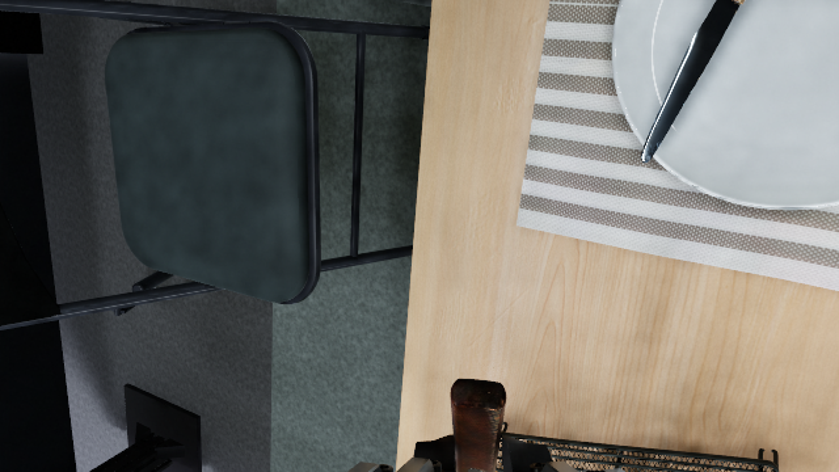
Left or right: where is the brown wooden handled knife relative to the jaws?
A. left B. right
B
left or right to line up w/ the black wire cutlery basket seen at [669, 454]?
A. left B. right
B
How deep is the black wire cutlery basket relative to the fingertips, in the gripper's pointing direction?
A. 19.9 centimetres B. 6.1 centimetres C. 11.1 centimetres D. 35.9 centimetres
A
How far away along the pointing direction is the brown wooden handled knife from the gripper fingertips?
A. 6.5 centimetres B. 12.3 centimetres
B
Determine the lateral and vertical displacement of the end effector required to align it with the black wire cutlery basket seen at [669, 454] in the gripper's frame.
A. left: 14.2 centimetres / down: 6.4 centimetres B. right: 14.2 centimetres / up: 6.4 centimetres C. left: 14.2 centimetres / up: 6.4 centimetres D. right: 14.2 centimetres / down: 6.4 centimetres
D
